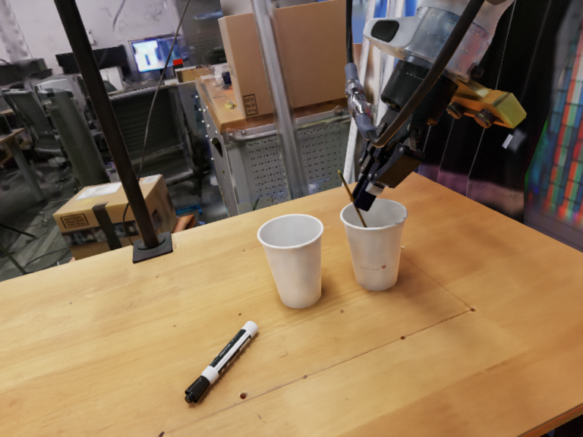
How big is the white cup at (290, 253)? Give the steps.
True size: about 12.9 cm
Endpoints: (290, 214), (290, 307)
Apparent size = 307 - 214 = 93 px
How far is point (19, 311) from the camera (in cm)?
61.7
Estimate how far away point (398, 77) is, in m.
0.422
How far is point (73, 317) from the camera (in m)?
0.582
